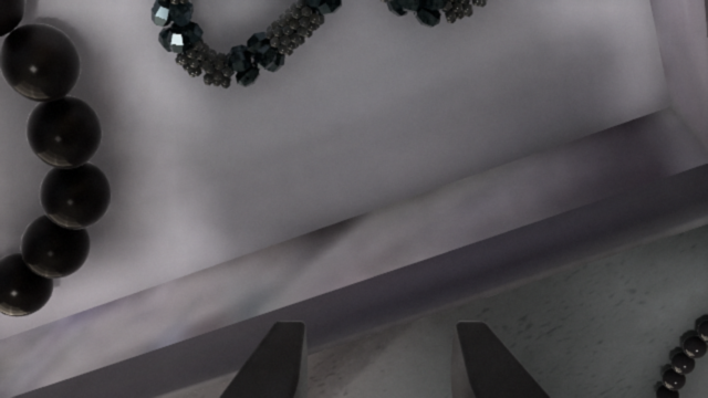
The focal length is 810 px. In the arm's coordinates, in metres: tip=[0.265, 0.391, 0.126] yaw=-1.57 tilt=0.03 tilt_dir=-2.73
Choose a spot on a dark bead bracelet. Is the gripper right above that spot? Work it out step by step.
Dark bead bracelet: pixel (245, 65)
Going straight down, the gripper lands at: (365, 105)
Gap right in the picture ≈ -0.025 m
Gap up in the picture ≈ 0.013 m
Picture right, in the arm's axes = (cos(yaw), sin(yaw)) = (cos(-1.57), sin(-1.57)) = (0.001, -1.000)
Picture up, in the arm's axes = (-sin(yaw), cos(yaw)) = (1.000, 0.001)
Move = gap right · picture right + gap up · picture up = -0.025 · (0.001, -1.000) + 0.013 · (1.000, 0.001) = (0.013, 0.025) m
Target = tip + move = (0.265, 0.391) + (0.013, 0.025) = (0.278, 0.416) m
Distance to move = √(0.013² + 0.025²) = 0.028 m
Lined up (within 0.02 m)? 0.028 ≥ 0.02, so no
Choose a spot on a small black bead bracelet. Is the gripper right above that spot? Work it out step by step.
Small black bead bracelet: pixel (679, 358)
Going straight down, the gripper lands at: (365, 105)
Gap right in the picture ≈ 0.087 m
Gap up in the picture ≈ -0.077 m
Picture right, in the arm's axes = (cos(yaw), sin(yaw)) = (cos(-1.57), sin(-1.57)) = (0.001, -1.000)
Picture up, in the arm's axes = (-sin(yaw), cos(yaw)) = (1.000, 0.001)
Move = gap right · picture right + gap up · picture up = 0.087 · (0.001, -1.000) + (-0.077) · (1.000, 0.001) = (-0.077, -0.087) m
Target = tip + move = (0.265, 0.391) + (-0.077, -0.087) = (0.188, 0.304) m
Distance to move = √((-0.077)² + (-0.087)²) = 0.116 m
Lined up (within 0.02 m)? 0.116 ≥ 0.02, so no
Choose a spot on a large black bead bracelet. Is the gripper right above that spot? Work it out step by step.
Large black bead bracelet: pixel (58, 125)
Going straight down, the gripper lands at: (365, 105)
Gap right in the picture ≈ -0.063 m
Gap up in the picture ≈ 0.003 m
Picture right, in the arm's axes = (cos(yaw), sin(yaw)) = (cos(-1.57), sin(-1.57)) = (0.001, -1.000)
Picture up, in the arm's axes = (-sin(yaw), cos(yaw)) = (1.000, 0.001)
Move = gap right · picture right + gap up · picture up = -0.063 · (0.001, -1.000) + 0.003 · (1.000, 0.001) = (0.003, 0.063) m
Target = tip + move = (0.265, 0.391) + (0.003, 0.063) = (0.268, 0.454) m
Distance to move = √(0.003² + 0.063²) = 0.063 m
Lined up (within 0.02 m)? 0.063 ≥ 0.02, so no
